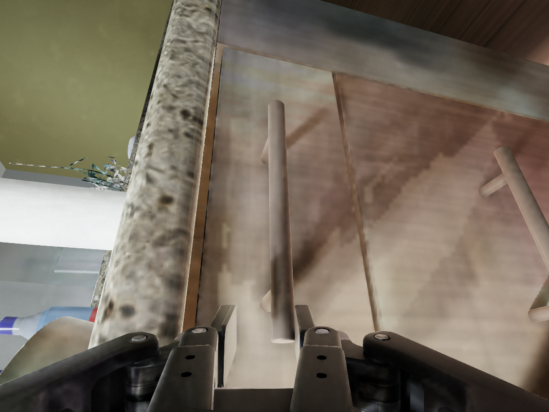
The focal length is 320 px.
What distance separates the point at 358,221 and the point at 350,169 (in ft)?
0.162

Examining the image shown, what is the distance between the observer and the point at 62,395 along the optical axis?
7.8 cm

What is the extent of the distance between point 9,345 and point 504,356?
0.680m

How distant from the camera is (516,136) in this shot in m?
0.362

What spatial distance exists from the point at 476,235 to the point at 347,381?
0.252m

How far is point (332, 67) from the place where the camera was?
33.4 centimetres

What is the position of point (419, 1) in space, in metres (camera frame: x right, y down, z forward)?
(0.623, -0.879, 1.382)

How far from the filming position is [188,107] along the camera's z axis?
0.692ft

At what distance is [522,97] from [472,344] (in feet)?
1.165

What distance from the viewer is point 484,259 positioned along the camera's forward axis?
258 mm

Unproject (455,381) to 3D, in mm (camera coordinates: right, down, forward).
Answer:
(44, 42, 77)

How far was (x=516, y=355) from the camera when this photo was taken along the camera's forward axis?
22.2cm

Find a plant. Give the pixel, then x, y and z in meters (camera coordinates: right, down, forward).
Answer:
(119, 175), at (-0.488, -0.095, 1.012)

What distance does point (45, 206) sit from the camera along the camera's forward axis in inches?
16.54

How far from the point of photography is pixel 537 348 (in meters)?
0.229

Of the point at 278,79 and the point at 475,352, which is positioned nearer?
the point at 475,352

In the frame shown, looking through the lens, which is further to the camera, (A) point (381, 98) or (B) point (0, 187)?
(B) point (0, 187)

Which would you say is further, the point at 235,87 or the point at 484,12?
the point at 484,12
